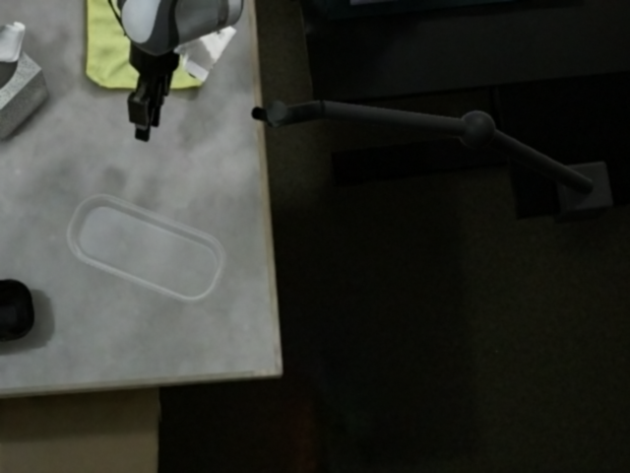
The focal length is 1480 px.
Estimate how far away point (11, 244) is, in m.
2.350
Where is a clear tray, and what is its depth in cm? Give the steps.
Pixel: (156, 236)
Edges: (71, 218), (221, 278)
Apparent span = √((221 - 71)² + (278 - 218)²) = 162 px
Physical span ≈ 25.4 cm
Depth = focal length × physical span / apparent span = 1480 × 25.4 / 162 = 232.0 cm
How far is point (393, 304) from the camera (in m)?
3.145
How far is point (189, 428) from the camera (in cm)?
306.1
